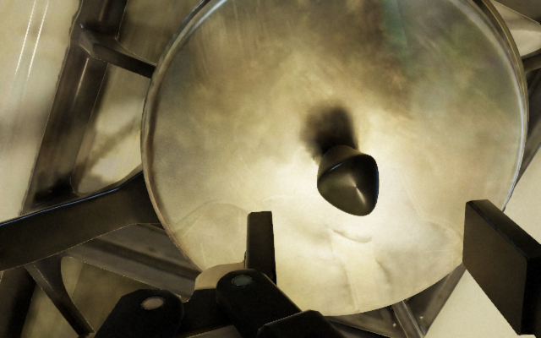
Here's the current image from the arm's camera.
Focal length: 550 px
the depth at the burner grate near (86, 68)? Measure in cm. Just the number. 29.3
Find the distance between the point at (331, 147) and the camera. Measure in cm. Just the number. 21.1
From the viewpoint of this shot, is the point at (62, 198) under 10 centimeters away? no
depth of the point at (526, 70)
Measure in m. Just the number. 0.279
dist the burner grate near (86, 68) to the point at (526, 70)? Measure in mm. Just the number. 227
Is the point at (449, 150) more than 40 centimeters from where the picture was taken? no
